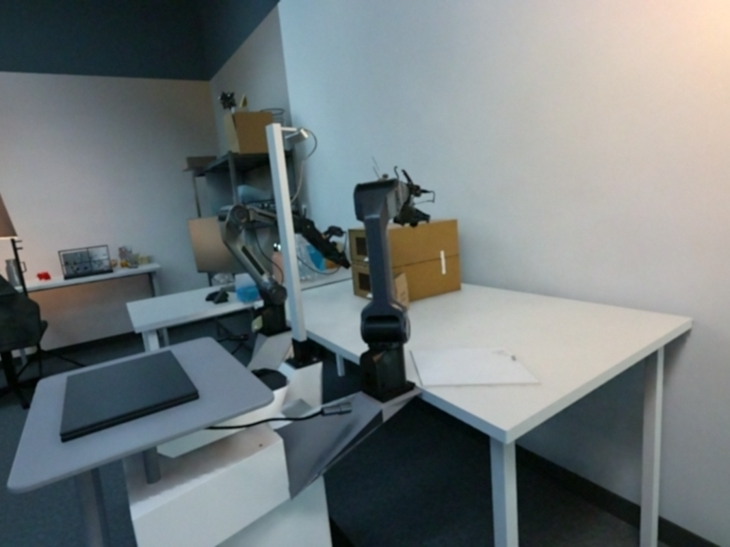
Operator: In this picture, how far from the camera is the white rectangular sheet at <472, 373>?
Robot: 92.2 cm
Operator: the depth at point <402, 470>?
Robot: 174.9 cm
Operator: Identify whichever of point <113, 448> and point <385, 188> lies farther from the camera.
Robot: point <385, 188>
